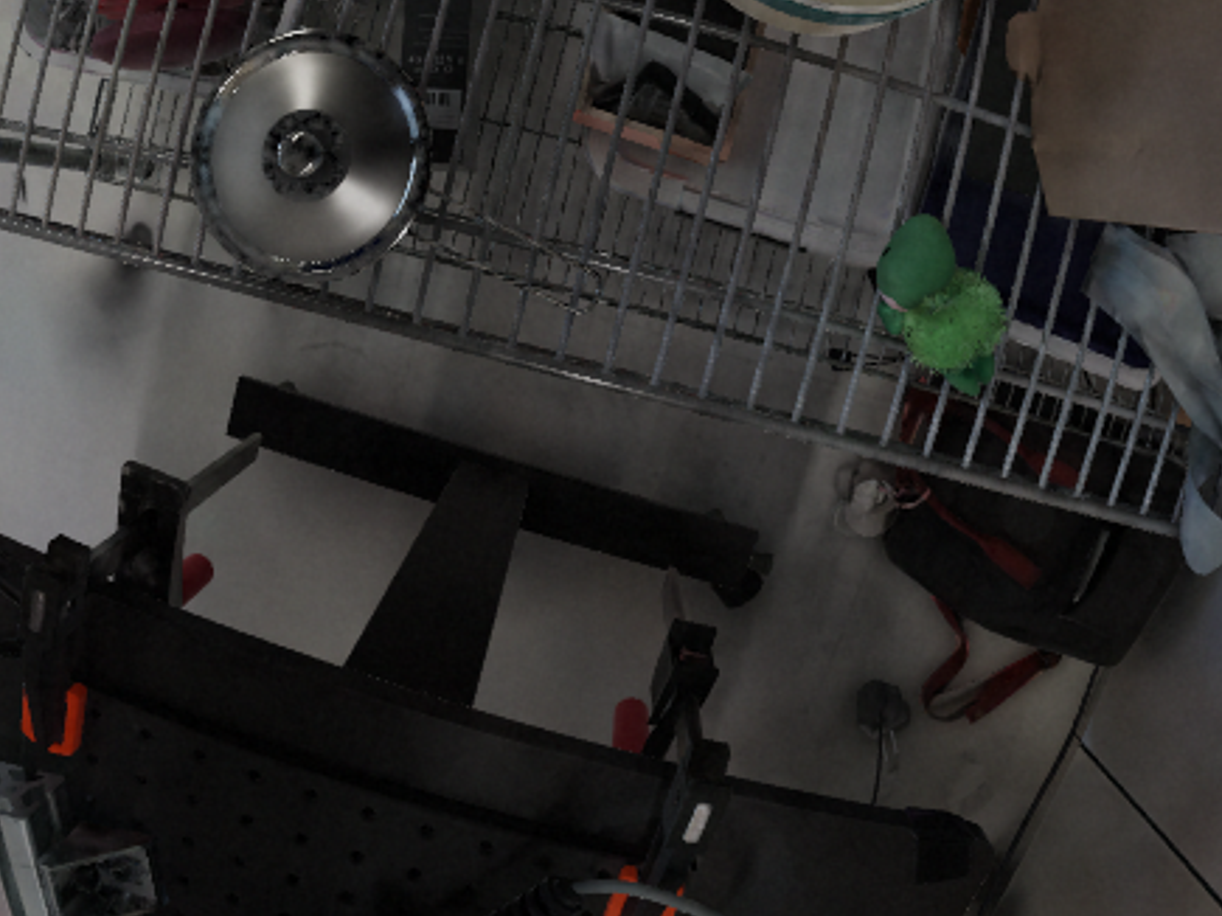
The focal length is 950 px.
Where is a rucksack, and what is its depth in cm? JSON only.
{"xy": [1096, 580], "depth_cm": 92.1}
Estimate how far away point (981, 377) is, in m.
0.365
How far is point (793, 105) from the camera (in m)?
0.762
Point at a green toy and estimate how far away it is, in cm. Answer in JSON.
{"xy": [967, 332], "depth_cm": 34.2}
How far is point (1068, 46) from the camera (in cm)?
33.6
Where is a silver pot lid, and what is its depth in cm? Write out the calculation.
Location: (307, 127)
Endpoints: (222, 243), (398, 67)
Span in pixels = sqrt((398 - 222)**2 + (243 - 67)**2) = 249 px
Real span ~ 9.6 cm
Depth = focal length * real span / span in pixels = 950 * 9.6 / 249 = 36.6 cm
